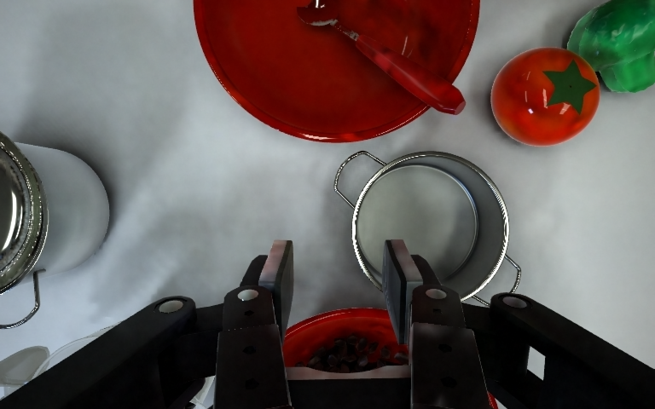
the red tomato at pixel column 550, row 77 depth (from camera)	23.0 cm
the metal container at pixel column 413, row 191 range from camera	27.7 cm
shallower of the red spoon at pixel column 374, row 50 and the point at column 632, row 227	the red spoon at pixel column 374, row 50
